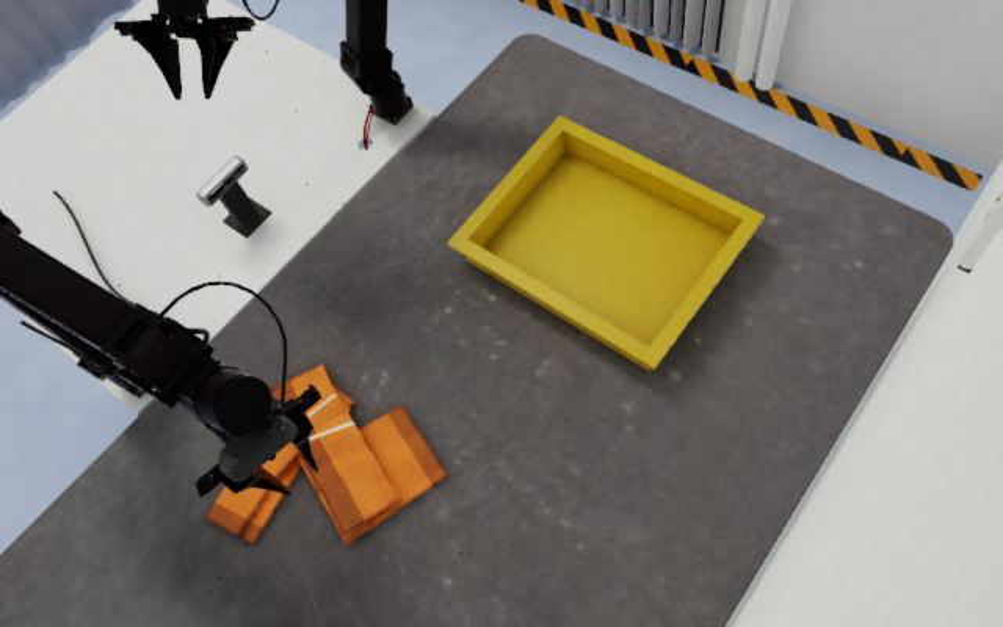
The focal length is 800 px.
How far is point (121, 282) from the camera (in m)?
1.295
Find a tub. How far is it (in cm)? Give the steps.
Location: (624, 243)
Opposite edges: (508, 172), (708, 294)
Size in pixels = √((708 - 508)² + (294 - 172)²) = 234 px
True size ≈ 35.6 cm
Depth = focal length · true size / size in pixels = 800 · 35.6 / 234 = 121.7 cm
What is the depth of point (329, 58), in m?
1.468
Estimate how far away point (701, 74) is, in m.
2.322
